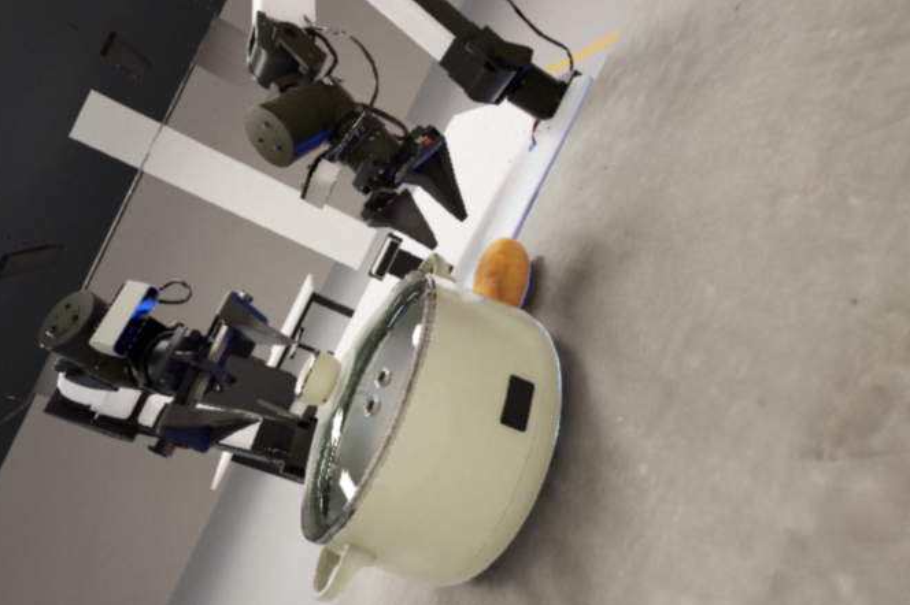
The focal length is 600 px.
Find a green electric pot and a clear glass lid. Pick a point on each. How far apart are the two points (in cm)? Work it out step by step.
Green electric pot: at (436, 501), depth ≈ 40.8 cm
Clear glass lid: at (355, 419), depth ≈ 43.0 cm
Offset across the image ≈ 7.9 cm
Depth offset = 43.0 − 40.8 = 2.2 cm
Straight-line distance = √(offset across the image² + depth offset²) = √(7.9² + 2.2²) = 8.2 cm
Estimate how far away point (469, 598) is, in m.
0.483
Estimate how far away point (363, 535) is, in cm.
41.8
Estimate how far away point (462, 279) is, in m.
0.863
